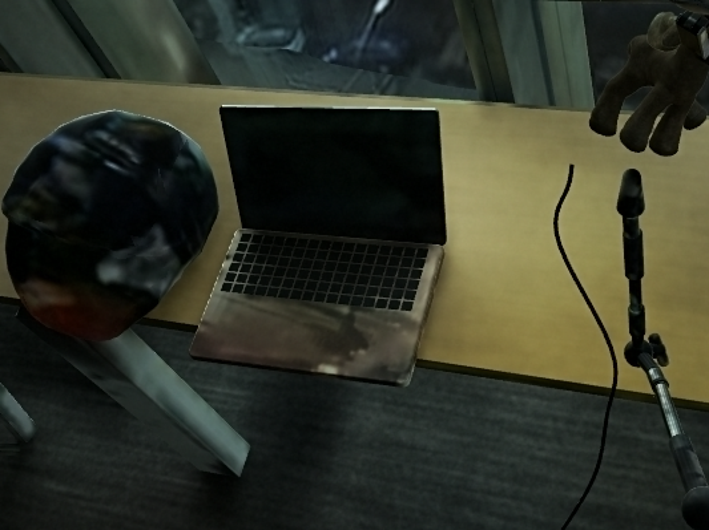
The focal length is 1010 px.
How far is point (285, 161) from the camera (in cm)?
147.2
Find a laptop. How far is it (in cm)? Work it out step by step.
Location: (343, 233)
Opposite edges: (308, 374), (341, 106)
Apparent size = sqrt((341 - 308)^2 + (374 - 106)^2) = 270 px
True size ≈ 37.4 cm
Depth = focal length * true size / apparent size = 1010 * 37.4 / 270 = 139.9 cm
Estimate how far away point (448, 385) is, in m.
2.190
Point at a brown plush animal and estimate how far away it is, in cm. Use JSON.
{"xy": [676, 61], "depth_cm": 116.7}
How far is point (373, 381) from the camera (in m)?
1.368
